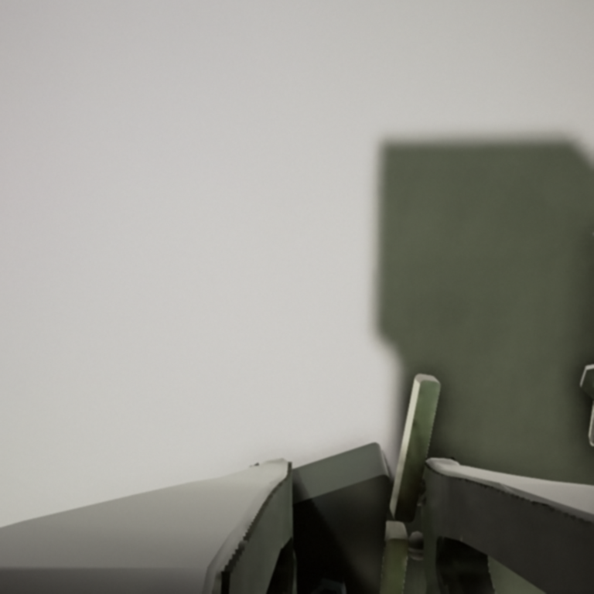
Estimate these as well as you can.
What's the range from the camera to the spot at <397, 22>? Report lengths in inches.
Approx. 3.7 inches.

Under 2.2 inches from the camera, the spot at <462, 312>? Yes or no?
No.

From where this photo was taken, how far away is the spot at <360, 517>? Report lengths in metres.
Approx. 0.093 metres.

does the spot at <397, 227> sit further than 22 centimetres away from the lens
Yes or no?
No.

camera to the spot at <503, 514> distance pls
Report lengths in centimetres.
Approx. 6.5 centimetres.

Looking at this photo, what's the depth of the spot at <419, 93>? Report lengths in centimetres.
Approx. 9.5 centimetres.

